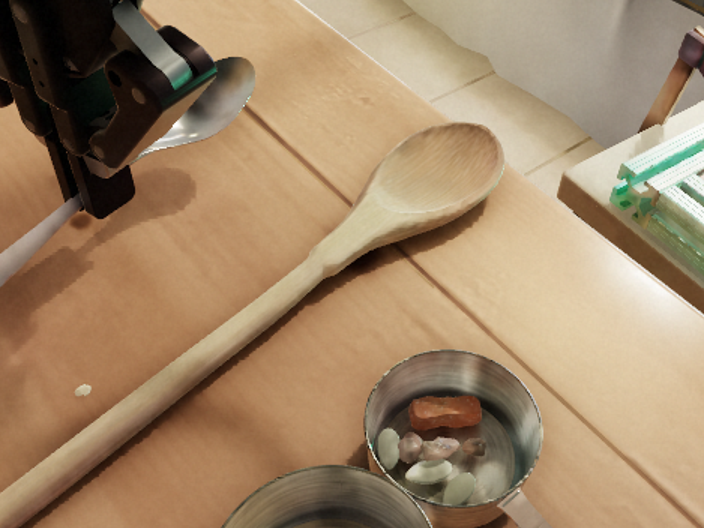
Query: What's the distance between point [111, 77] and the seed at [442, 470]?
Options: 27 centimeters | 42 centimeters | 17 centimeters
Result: 17 centimeters
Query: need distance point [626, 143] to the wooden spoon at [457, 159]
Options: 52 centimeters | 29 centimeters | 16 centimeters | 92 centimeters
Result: 29 centimeters
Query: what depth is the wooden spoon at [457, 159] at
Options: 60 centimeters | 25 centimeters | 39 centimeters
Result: 39 centimeters
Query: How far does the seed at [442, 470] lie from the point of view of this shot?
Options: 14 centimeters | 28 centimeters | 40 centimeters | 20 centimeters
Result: 28 centimeters
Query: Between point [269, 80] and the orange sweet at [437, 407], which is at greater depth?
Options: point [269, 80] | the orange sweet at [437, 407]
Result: point [269, 80]
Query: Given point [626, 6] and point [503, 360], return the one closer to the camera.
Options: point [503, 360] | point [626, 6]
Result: point [503, 360]
